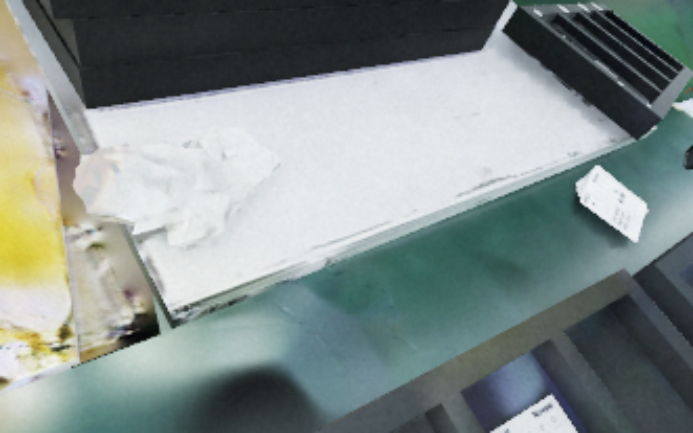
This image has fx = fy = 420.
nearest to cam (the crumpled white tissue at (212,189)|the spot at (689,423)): the crumpled white tissue at (212,189)
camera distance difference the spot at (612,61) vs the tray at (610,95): 9.4 cm
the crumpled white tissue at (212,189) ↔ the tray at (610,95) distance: 50.1 cm
